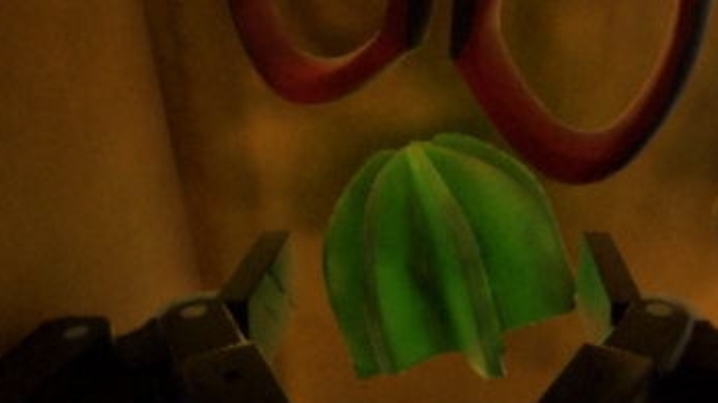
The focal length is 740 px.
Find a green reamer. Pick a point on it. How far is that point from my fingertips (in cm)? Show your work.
Where the fingertips would meet: pixel (436, 256), depth ≈ 18.7 cm
Green reamer: pixel (400, 286), depth ≈ 16.3 cm
Ahead = object depth - fingertip depth = 16.3 - 18.7 = -2.4 cm
Right of the fingertips ≈ -0.7 cm
Down from the fingertips ≈ 0.2 cm
Straight-line distance = sqrt(ahead^2 + right^2 + down^2) = sqrt((-2.4)^2 + (-0.7)^2 + 0.2^2) = 2.5 cm
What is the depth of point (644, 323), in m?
0.130
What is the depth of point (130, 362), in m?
0.127
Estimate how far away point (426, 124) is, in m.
0.191
